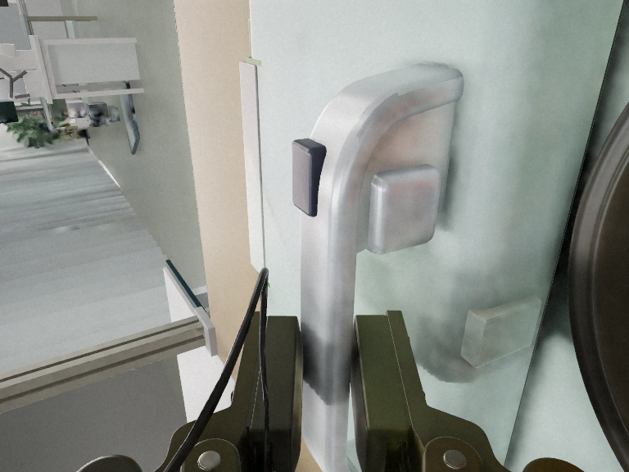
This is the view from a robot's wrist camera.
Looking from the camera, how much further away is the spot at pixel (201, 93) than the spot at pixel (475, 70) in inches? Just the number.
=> 18.5
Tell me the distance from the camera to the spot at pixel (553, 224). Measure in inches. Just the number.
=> 5.2
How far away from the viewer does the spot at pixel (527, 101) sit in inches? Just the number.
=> 4.3
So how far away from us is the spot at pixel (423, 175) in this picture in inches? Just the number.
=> 4.6
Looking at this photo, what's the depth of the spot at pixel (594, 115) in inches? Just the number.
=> 4.8
